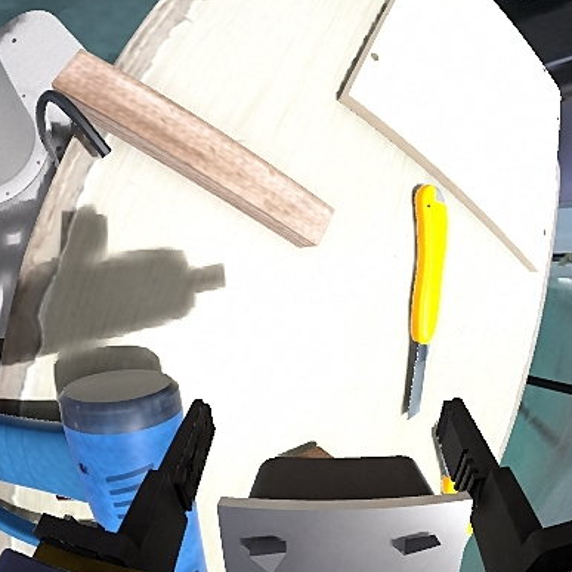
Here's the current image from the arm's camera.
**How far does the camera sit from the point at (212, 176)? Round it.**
22 centimetres

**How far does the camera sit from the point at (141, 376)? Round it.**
21 centimetres

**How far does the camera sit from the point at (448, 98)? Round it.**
33 centimetres

